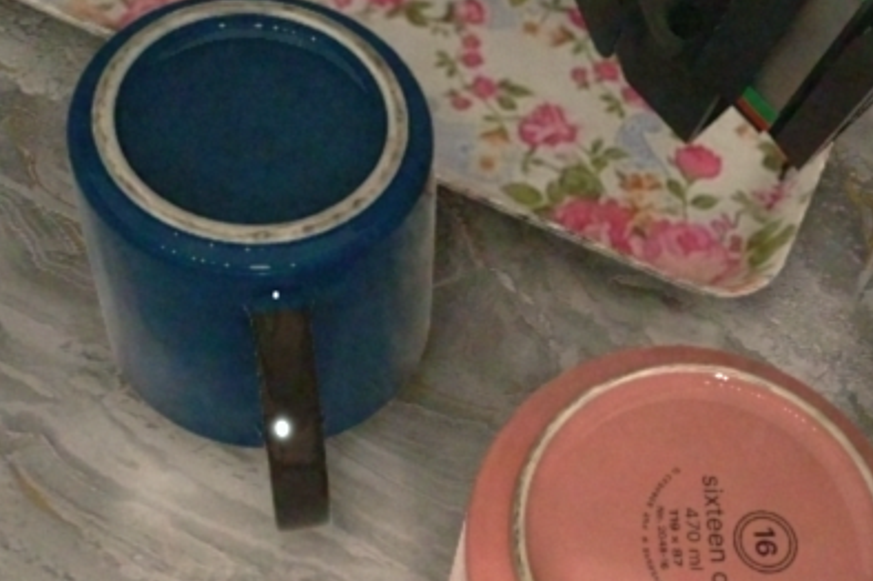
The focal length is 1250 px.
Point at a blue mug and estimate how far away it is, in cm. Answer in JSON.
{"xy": [262, 129], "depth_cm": 28.7}
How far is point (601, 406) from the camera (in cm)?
23.1
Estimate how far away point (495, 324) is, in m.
0.371
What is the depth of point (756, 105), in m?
0.182
